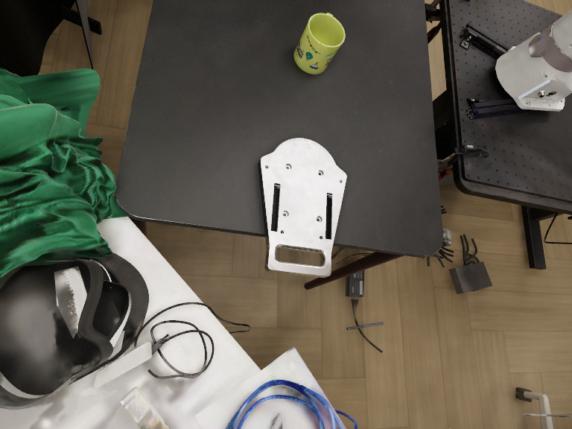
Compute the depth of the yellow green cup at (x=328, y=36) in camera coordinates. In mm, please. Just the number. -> 855
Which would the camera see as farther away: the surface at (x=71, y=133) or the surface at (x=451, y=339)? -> surface at (x=451, y=339)
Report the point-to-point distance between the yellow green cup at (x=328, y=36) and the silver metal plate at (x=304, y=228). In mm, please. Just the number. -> 450
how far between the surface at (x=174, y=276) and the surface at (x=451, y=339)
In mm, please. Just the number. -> 1431
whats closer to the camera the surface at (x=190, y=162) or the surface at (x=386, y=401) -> surface at (x=190, y=162)
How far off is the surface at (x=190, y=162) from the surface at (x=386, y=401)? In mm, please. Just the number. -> 1280
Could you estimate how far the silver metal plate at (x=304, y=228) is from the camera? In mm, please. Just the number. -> 735
